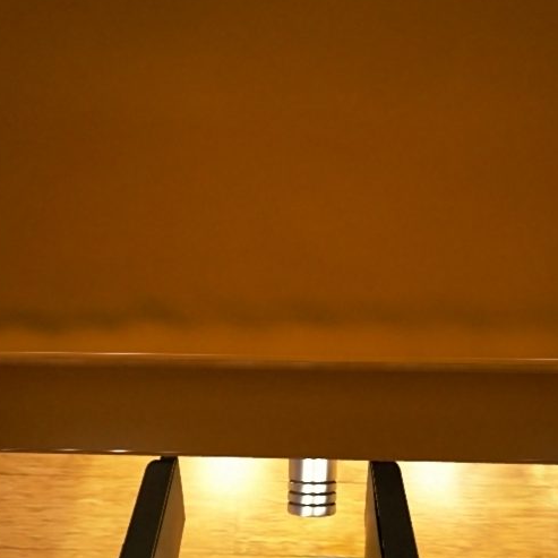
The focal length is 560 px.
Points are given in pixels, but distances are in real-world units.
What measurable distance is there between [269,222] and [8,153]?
0.04 metres

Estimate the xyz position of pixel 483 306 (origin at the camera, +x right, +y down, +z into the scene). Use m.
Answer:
(0.025, 0.003, 0.068)

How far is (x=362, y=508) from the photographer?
1078mm

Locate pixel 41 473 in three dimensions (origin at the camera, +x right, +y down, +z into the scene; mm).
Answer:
(-475, 389, 1132)

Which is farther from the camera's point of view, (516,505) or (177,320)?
(516,505)

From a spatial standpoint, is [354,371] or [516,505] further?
[516,505]

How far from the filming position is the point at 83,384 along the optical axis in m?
0.08

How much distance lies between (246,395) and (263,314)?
0.060ft

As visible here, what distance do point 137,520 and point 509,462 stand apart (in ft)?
0.23

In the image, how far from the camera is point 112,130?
0.08m

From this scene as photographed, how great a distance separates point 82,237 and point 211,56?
31mm

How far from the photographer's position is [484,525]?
105.8cm

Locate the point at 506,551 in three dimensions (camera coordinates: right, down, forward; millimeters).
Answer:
(428, 512, 1045)

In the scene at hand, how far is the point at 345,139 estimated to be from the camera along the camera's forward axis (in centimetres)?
7.4

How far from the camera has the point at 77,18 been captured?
0.08m

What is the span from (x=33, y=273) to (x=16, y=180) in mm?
13

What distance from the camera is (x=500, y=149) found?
72 millimetres

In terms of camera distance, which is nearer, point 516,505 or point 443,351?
point 443,351

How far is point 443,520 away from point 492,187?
113.6cm

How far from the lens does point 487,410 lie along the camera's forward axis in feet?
0.26

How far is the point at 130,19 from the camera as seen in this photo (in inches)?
3.16
